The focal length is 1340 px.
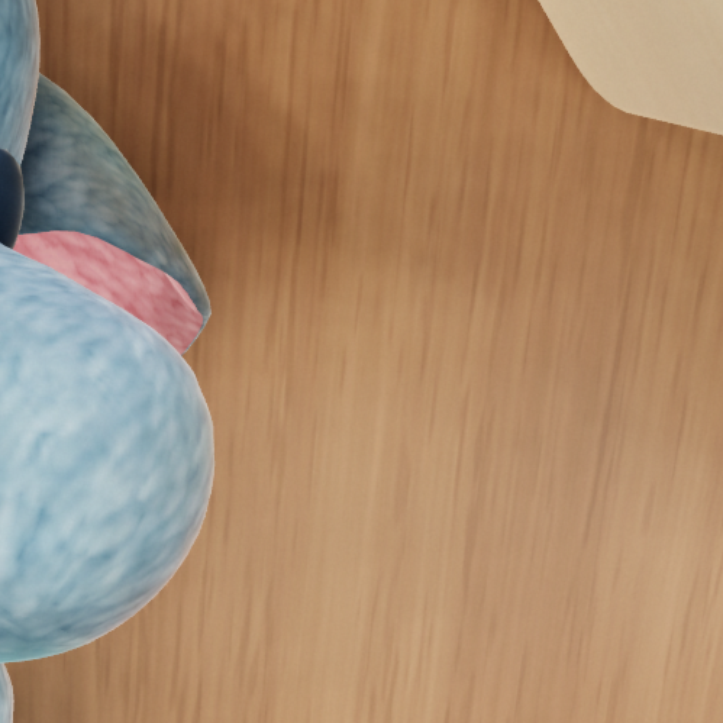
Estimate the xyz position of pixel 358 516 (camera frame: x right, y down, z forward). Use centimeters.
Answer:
(0.0, 1.6, 13.9)

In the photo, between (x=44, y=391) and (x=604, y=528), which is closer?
(x=44, y=391)

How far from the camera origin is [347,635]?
0.467 ft

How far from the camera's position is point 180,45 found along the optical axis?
123 millimetres

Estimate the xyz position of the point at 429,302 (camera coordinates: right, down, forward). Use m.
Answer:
(0.007, -0.006, 0.134)

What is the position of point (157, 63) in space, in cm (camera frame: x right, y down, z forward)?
(-1.9, -2.8, 12.3)

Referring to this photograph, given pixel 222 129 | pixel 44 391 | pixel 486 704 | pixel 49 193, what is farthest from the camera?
pixel 486 704

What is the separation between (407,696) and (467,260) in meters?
0.048

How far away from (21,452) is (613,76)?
84 millimetres

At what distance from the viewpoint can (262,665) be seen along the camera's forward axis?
0.464 ft

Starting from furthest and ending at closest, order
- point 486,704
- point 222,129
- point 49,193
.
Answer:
1. point 486,704
2. point 222,129
3. point 49,193

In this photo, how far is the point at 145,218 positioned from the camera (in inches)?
3.26

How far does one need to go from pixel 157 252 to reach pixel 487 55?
0.056 meters

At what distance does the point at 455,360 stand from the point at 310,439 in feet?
0.055

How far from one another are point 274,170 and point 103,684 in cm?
5.7

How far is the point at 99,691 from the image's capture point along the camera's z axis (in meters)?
0.139

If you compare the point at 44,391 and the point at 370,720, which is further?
the point at 370,720

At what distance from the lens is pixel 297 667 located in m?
0.142

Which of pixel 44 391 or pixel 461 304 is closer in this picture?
pixel 44 391

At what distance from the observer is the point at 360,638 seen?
14.3 centimetres

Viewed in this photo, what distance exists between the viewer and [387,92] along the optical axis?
0.128 metres

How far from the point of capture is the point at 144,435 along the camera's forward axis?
51mm

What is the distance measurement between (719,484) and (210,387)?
2.20 inches
